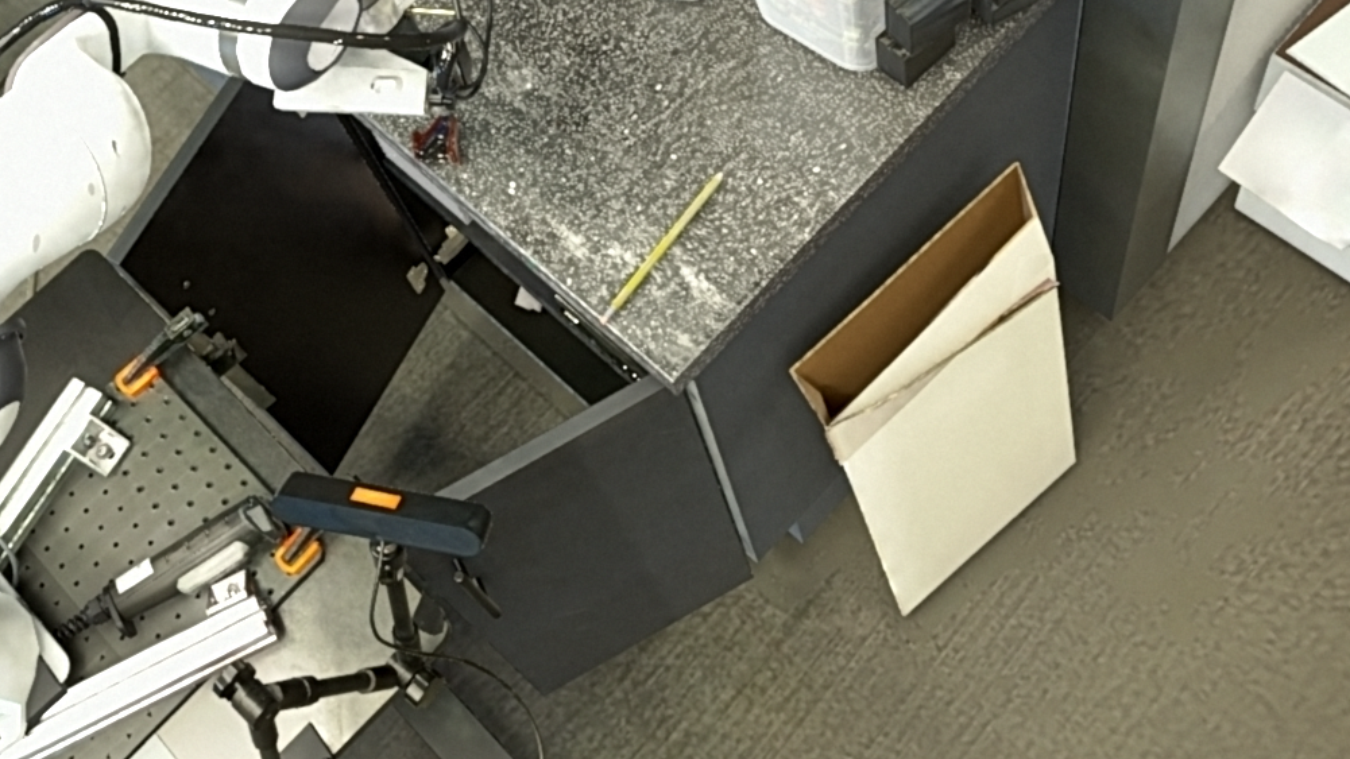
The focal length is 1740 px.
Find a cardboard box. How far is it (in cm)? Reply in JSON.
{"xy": [950, 438], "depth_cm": 195.5}
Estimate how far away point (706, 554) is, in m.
2.050
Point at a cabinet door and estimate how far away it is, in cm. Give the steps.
Position in the image: (638, 557)
Edges: (457, 613), (713, 468)
Apparent size = √((713 - 457)² + (613 - 468)²) = 294 px
True size ≈ 30.7 cm
Depth = focal length · true size / apparent size = 1740 · 30.7 / 294 = 181.7 cm
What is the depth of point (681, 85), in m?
1.695
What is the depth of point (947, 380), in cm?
185.0
